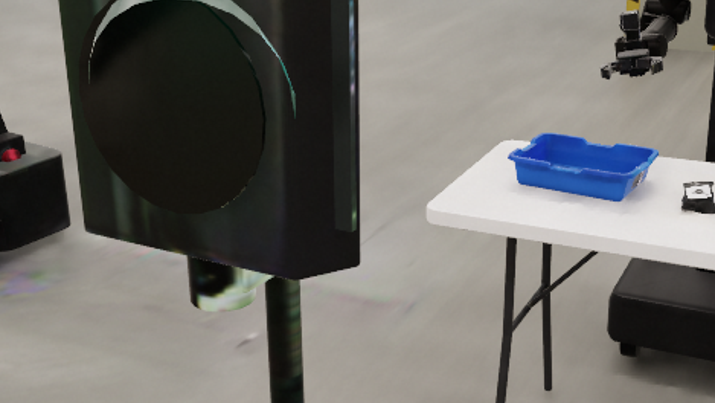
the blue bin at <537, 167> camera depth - 2.49 meters
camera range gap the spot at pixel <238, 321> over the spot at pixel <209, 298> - 2.34 meters
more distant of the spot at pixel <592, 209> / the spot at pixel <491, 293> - the spot at pixel <491, 293>
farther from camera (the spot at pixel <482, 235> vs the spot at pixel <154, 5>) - the spot at pixel <482, 235>
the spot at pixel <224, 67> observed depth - 1.00 meters
